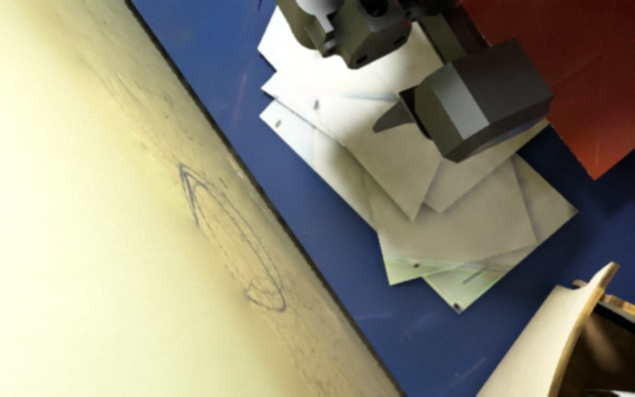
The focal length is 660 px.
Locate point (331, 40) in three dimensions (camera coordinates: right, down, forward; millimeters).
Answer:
(6, -63, 264)

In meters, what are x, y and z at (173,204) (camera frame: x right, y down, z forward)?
(-0.069, 0.003, 0.315)

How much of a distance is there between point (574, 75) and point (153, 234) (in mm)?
266

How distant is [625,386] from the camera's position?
1.381ft

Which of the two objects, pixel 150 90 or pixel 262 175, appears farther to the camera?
pixel 262 175

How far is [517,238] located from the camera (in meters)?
0.439

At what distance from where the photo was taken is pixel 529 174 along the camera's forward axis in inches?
17.45

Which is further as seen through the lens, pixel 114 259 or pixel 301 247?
pixel 301 247

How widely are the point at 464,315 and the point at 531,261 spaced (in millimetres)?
57

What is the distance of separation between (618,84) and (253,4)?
26.2 centimetres

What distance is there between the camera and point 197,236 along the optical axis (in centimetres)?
31.6

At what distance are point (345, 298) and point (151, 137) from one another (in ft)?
0.608

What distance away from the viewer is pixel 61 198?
22.0 centimetres

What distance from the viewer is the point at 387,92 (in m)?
0.458

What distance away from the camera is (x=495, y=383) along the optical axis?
41.1 cm

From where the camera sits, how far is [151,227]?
10.72 inches

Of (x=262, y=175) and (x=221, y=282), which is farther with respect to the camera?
(x=262, y=175)
